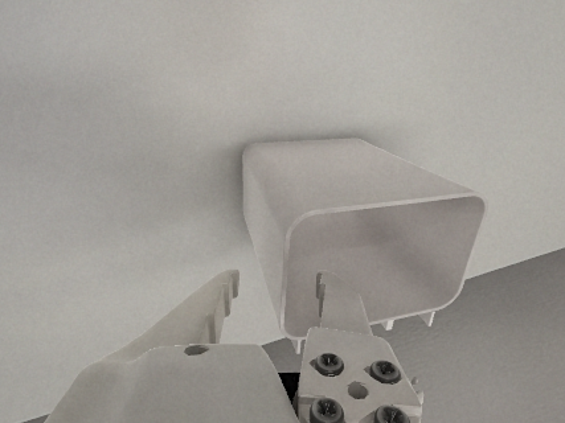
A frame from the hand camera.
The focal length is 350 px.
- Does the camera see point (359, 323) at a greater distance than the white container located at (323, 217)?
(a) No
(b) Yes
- (a)
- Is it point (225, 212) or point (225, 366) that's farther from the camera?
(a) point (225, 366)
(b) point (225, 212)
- (b)
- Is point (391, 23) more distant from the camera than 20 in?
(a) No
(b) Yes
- (a)
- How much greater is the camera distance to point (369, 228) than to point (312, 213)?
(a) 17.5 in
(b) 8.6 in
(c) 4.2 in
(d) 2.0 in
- (c)
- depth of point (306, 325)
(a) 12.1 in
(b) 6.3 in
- (b)
